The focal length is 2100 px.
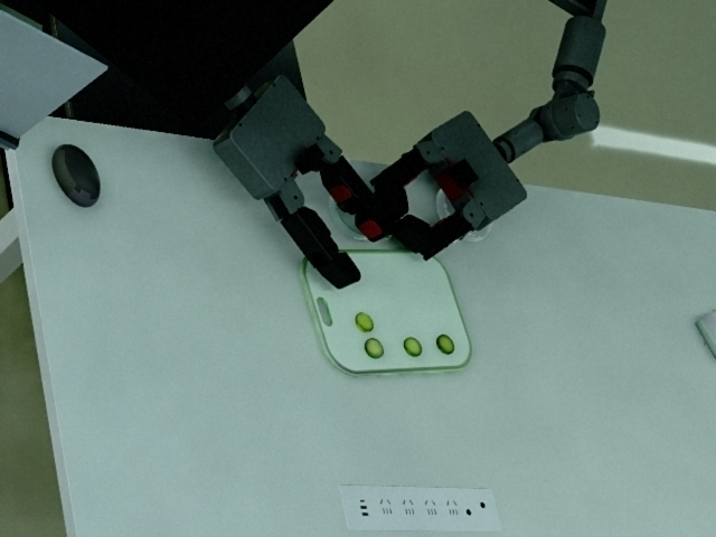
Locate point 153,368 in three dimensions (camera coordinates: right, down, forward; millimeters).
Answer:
(-285, 140, 2932)

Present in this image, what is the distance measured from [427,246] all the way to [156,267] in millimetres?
485

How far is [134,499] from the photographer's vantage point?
2.81 m

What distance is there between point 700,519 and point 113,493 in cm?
112.1

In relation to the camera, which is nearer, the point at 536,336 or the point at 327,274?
the point at 327,274

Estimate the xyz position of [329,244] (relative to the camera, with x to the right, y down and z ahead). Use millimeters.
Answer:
(-42, -36, 3129)

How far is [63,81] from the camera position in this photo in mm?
2593

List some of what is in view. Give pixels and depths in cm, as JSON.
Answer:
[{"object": "white power strip", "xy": [382, 502], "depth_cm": 307.0}, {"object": "white cutting board", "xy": [407, 304], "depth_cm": 327.6}, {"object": "black computer mouse", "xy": [78, 175], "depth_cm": 296.3}]

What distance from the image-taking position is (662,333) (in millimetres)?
3623

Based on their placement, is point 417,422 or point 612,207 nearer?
point 417,422

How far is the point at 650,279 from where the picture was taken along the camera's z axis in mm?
3669

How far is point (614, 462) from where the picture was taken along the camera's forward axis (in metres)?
3.41

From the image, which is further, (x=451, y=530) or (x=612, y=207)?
(x=612, y=207)

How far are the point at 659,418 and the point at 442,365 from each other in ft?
1.52

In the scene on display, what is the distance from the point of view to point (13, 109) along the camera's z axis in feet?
8.77

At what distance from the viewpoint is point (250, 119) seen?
121.87 inches

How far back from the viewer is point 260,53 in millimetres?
2472

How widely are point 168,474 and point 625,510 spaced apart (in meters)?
0.86
